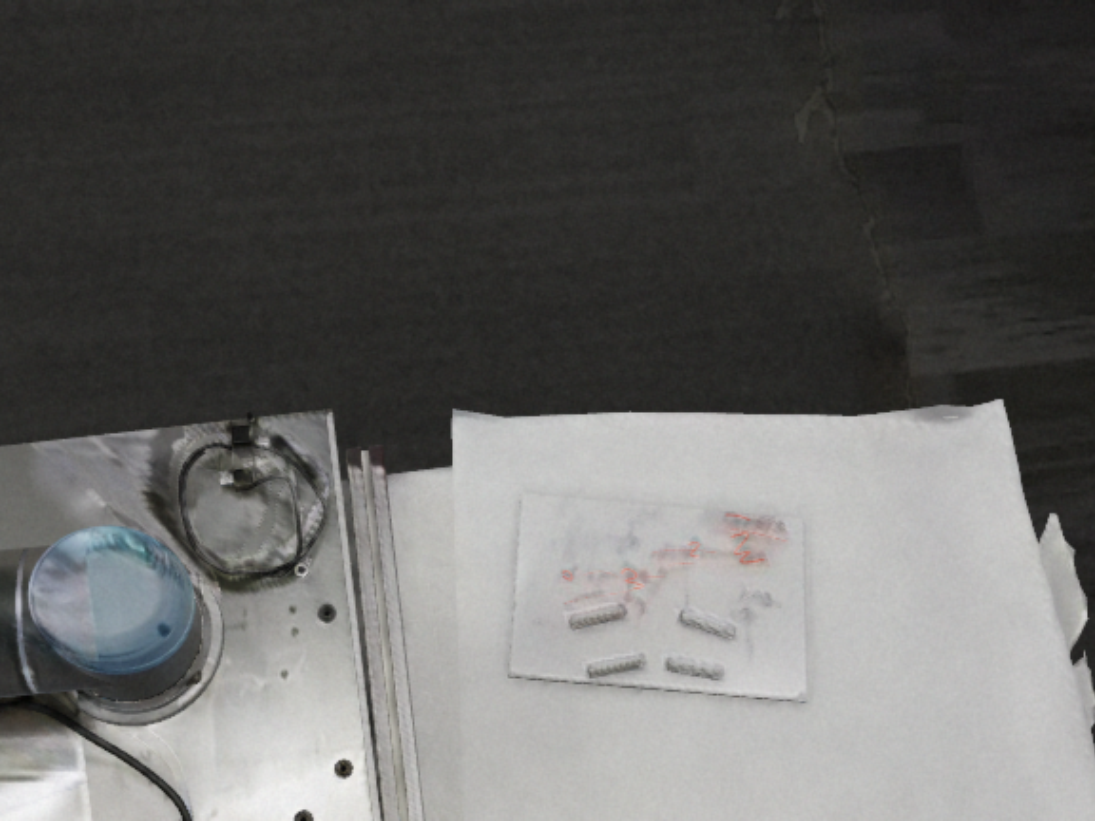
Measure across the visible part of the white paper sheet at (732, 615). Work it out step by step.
True span ≈ 62.3 cm
Opposite edges: (458, 620), (1056, 610)
Span in pixels = √((1056 − 458)² + (620 − 610)²) = 598 px
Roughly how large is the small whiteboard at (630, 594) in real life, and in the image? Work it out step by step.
True span ≈ 30.2 cm
Opposite edges: (515, 585), (805, 610)
Span in pixels = √((805 − 515)² + (610 − 585)²) = 291 px
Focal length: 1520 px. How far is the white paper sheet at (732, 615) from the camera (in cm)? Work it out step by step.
Distance = focal length × true span ÷ span in pixels = 1520 × 62.3 ÷ 598 = 158.4 cm
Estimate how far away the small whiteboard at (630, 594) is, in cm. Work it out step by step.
Distance = focal length × true span ÷ span in pixels = 1520 × 30.2 ÷ 291 = 157.7 cm
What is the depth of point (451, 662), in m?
1.532
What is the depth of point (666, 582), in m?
1.573
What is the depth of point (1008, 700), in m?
1.547
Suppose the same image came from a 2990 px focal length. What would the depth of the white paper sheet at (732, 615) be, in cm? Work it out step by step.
Distance = focal length × true span ÷ span in pixels = 2990 × 62.3 ÷ 598 = 311.5 cm
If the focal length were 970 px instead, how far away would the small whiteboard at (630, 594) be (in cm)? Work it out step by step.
Distance = focal length × true span ÷ span in pixels = 970 × 30.2 ÷ 291 = 100.7 cm
